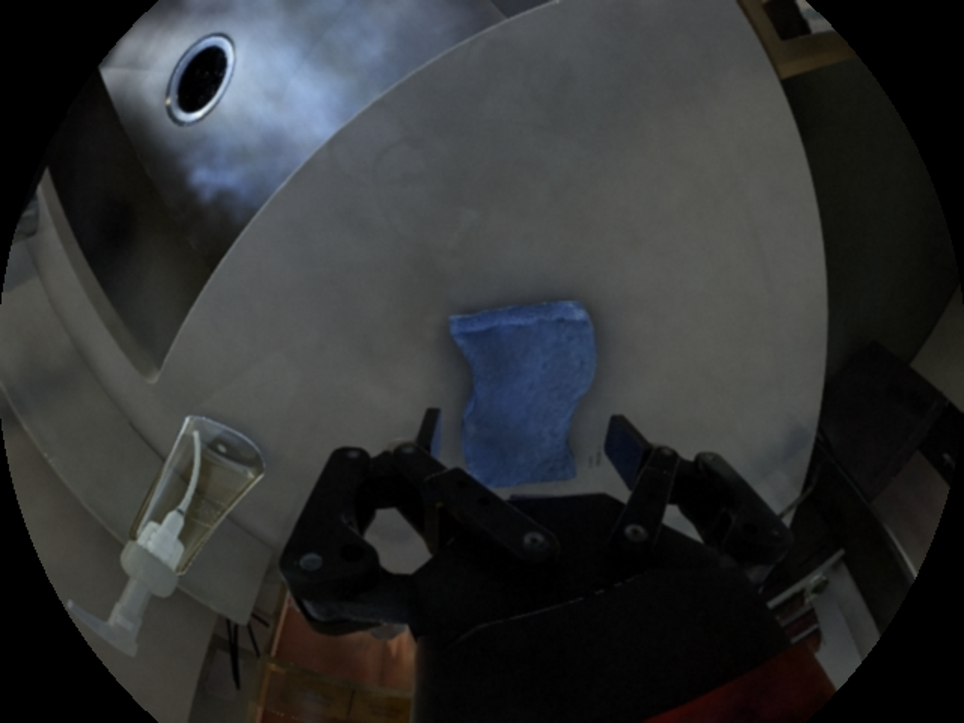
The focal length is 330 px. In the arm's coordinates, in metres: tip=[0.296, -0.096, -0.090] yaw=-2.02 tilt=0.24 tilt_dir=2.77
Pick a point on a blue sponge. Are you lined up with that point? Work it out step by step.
Blue sponge: pixel (508, 433)
Where the gripper would land: (523, 414)
Offset right in the image ~ -0.006 m
Offset up in the image ~ -0.013 m
Image right, in the arm's axes = (cos(yaw), sin(yaw)) = (cos(-2.02), sin(-2.02)) = (-0.434, -0.901)
Image up, in the arm's axes = (-sin(yaw), cos(yaw)) = (0.901, -0.434)
Move = offset right * image right + offset up * image up = -0.006 * (-0.434, -0.901) + (-0.013) * (0.901, -0.434) = (-0.009, 0.011) m
Target = tip + move = (0.296, -0.096) + (-0.009, 0.011) = (0.287, -0.085) m
Distance to move = sqrt((-0.009)**2 + 0.011**2) = 0.014 m
Lined up (within 0.02 m)? 0.014 < 0.02, so yes
